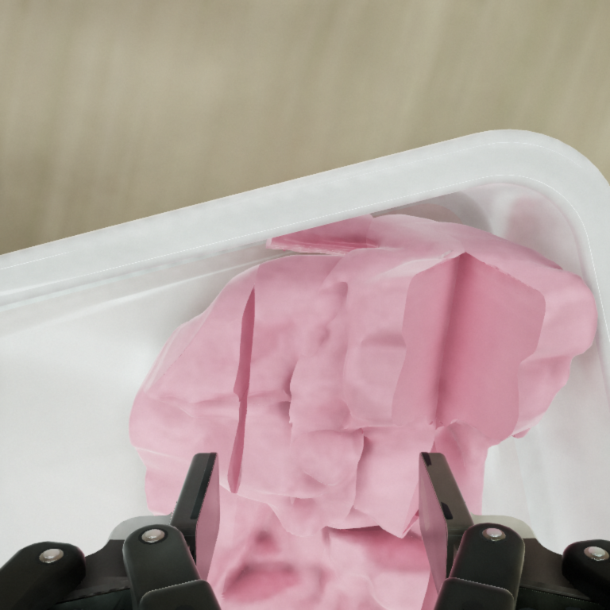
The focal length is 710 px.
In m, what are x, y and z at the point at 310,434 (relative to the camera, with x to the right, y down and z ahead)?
(0.002, 0.041, 0.223)

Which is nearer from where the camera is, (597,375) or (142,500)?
(597,375)

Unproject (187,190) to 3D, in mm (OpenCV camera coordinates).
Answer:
(-47, -46, 285)

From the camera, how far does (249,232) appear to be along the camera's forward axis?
189mm

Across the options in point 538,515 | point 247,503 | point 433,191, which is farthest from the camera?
point 538,515

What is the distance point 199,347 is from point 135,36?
0.428ft

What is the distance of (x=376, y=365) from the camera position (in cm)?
20.1

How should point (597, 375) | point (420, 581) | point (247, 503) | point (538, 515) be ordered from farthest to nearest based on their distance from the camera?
point (538, 515), point (247, 503), point (420, 581), point (597, 375)

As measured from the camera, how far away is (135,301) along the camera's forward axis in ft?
0.960

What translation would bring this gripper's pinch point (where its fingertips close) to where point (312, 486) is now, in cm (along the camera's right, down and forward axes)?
(-0.1, 1.1, 3.4)

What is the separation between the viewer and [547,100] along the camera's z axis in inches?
10.89

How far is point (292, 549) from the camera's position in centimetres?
27.3

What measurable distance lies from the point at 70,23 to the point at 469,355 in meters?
0.193

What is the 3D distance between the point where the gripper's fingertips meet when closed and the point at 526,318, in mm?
71

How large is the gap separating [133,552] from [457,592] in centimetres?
6.1

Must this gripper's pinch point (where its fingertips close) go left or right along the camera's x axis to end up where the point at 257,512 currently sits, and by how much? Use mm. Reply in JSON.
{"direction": "left", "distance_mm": 22}

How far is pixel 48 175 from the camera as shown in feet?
0.930

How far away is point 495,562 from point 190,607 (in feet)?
0.185

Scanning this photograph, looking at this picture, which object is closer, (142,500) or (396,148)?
(396,148)

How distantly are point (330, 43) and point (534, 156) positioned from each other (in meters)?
0.118

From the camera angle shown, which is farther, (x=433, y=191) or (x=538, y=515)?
(x=538, y=515)

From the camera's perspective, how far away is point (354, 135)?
0.280 meters

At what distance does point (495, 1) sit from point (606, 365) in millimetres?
150

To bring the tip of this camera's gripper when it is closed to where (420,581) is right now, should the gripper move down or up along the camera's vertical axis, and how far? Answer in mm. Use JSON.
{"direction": "down", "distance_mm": 46}

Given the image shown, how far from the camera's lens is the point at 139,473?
311 millimetres

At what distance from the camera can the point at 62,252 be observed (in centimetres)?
19.0

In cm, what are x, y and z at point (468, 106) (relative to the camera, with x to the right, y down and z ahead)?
(6.4, -7.8, 27.7)
